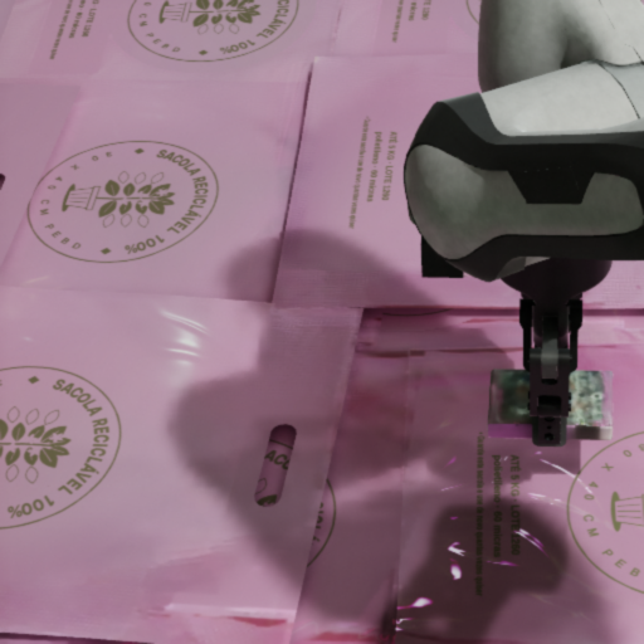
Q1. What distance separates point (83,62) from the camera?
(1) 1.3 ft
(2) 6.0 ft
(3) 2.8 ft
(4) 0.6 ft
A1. (2) 6.0 ft

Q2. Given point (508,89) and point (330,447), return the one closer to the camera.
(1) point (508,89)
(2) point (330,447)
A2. (1) point (508,89)

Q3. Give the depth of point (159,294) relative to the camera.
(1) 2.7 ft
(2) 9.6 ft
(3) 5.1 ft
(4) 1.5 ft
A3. (3) 5.1 ft

